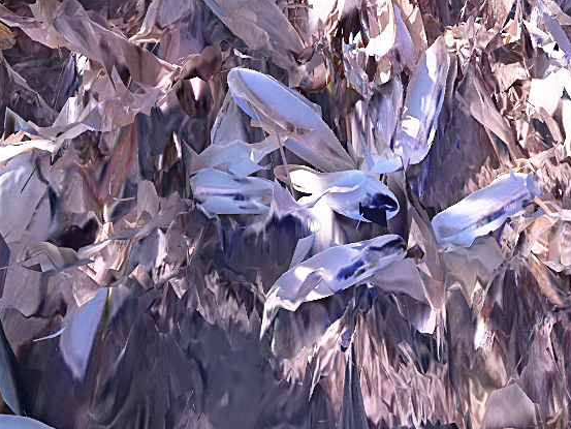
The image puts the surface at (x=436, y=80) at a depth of 613 mm.
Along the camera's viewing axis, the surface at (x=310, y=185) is 621 mm out.
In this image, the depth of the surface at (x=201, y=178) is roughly 624 mm.
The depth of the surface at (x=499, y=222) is 548 mm.
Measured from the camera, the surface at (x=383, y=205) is 560 mm away.
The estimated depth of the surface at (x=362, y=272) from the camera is 571 mm.
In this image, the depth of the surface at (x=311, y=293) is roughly 559 mm.
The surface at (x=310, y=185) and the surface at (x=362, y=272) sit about 161 mm from each other.
